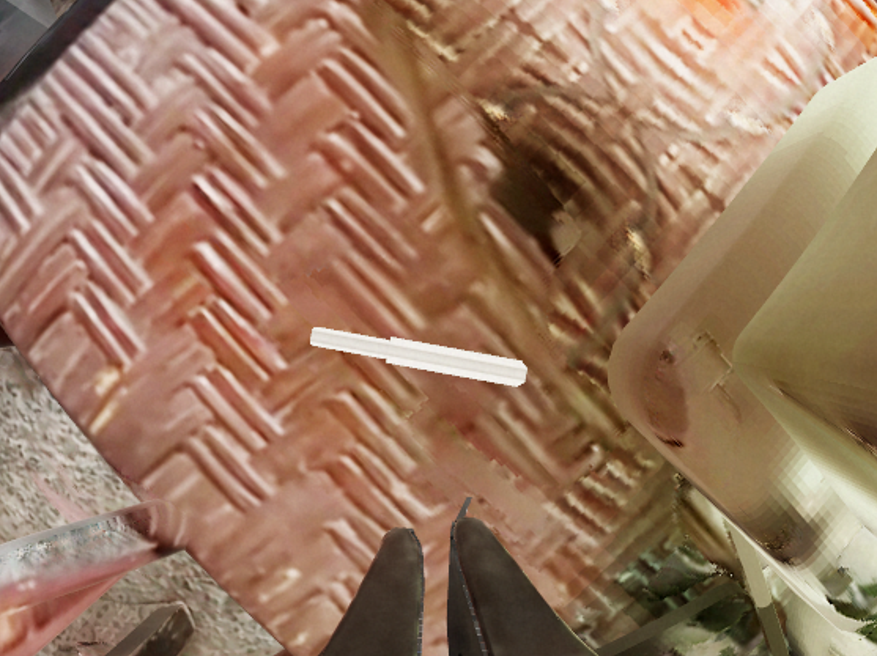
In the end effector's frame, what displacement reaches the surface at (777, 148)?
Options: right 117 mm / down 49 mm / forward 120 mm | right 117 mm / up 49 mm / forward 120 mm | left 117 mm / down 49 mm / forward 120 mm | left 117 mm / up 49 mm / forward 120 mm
right 117 mm / up 49 mm / forward 120 mm

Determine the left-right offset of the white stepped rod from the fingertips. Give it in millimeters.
Left 8 mm

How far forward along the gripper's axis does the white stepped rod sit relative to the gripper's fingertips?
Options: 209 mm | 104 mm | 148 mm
104 mm

